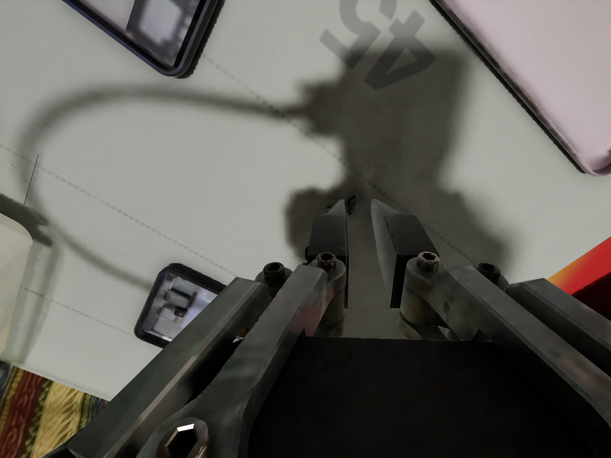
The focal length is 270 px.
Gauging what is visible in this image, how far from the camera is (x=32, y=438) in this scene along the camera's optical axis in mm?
355

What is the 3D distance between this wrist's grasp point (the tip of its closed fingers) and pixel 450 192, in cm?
4.9

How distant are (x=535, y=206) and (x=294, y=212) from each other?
0.127 m

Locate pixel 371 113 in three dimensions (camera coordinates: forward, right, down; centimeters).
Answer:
(12.0, 3.1, -5.3)

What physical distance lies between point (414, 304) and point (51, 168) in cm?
18.7

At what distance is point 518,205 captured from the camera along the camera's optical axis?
13.2cm

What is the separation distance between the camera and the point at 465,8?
0.097 meters

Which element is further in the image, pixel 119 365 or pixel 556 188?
pixel 119 365

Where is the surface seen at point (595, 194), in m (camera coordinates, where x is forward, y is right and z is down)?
(0.125, 0.148, -0.017)

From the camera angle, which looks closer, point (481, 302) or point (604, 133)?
point (481, 302)

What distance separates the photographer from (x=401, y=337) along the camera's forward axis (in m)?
0.186

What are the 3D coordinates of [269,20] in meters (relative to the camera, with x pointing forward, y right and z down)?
(0.109, -0.014, -0.083)

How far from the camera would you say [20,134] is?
14.4 cm

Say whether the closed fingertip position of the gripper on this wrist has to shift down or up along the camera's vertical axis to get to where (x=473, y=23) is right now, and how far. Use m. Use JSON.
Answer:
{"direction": "up", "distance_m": 0.067}

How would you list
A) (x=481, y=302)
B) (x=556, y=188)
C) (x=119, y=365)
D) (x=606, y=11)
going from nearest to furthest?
(x=481, y=302) < (x=606, y=11) < (x=556, y=188) < (x=119, y=365)

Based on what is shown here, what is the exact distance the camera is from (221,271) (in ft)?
0.568

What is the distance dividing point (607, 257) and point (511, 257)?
30.0 centimetres

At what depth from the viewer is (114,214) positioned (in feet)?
0.528

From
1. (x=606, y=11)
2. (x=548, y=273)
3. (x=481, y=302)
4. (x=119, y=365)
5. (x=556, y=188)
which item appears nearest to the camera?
(x=481, y=302)

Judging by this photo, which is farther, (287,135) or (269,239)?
(269,239)

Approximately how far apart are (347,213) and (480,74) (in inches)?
3.34

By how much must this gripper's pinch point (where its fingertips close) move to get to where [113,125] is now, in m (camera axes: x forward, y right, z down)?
(0.004, -0.117, -0.037)

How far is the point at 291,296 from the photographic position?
5.0 centimetres

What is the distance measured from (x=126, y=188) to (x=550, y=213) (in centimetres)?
22.7

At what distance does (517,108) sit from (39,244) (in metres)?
0.270

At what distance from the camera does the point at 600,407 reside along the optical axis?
29mm

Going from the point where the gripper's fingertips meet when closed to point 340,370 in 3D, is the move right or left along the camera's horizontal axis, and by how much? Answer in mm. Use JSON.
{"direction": "left", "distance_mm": 21}
